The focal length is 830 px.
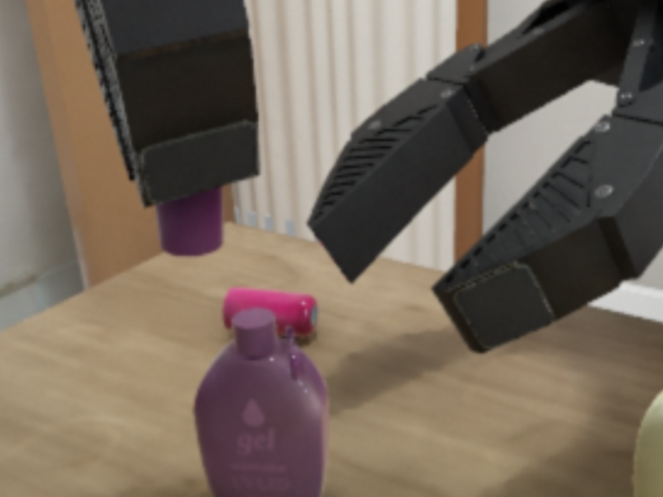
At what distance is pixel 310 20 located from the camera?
193.7 cm

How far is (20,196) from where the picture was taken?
1.887 metres

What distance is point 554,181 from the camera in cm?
22.2

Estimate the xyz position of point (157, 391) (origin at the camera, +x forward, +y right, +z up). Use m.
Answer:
(0.314, -0.063, -0.053)

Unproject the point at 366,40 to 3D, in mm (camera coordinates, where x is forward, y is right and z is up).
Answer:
(1873, 84, 474)

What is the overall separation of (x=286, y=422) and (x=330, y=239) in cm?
6.5

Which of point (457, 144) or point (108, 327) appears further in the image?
point (108, 327)

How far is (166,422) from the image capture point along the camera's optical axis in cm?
29.5

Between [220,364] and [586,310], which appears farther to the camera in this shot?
[586,310]

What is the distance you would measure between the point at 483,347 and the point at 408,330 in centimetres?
12.1

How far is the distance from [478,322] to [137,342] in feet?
0.580

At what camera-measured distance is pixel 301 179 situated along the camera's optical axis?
2129 millimetres

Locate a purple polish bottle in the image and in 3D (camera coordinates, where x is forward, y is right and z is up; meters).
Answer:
(266,417), at (0.230, -0.017, -0.046)

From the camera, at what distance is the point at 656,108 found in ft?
0.728

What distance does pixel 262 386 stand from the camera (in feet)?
0.745

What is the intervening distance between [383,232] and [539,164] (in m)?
1.544

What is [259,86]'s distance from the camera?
210.9 centimetres

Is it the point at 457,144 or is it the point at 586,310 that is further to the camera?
the point at 586,310
